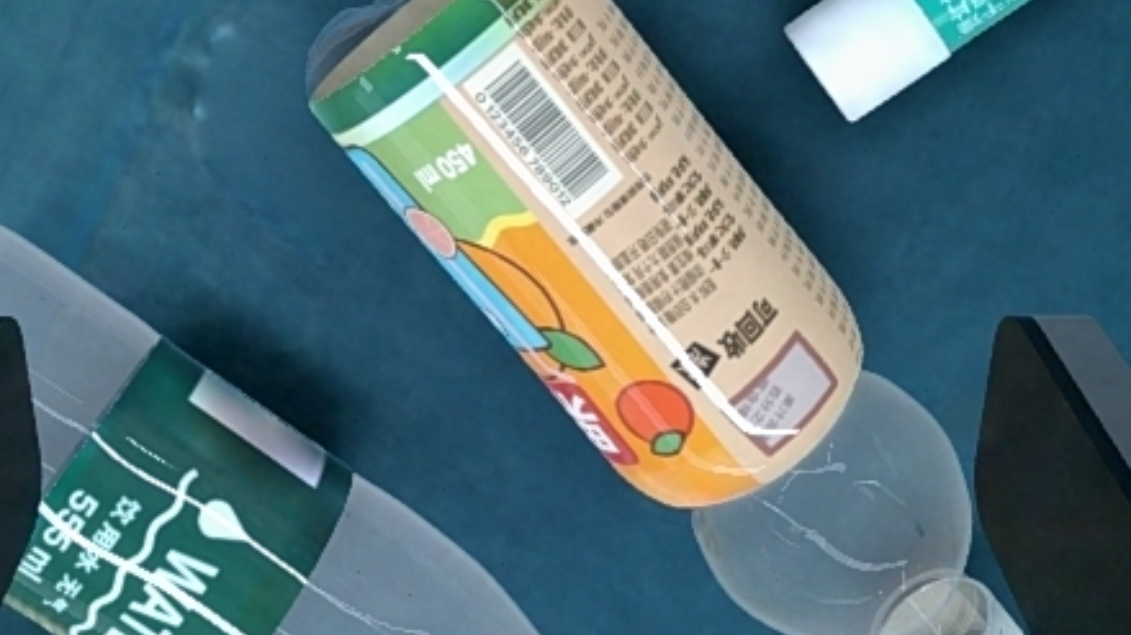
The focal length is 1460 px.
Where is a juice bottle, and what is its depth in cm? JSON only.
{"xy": [463, 142], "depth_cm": 27.3}
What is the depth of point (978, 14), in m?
0.30
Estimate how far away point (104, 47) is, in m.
0.34
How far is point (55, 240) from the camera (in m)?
0.35
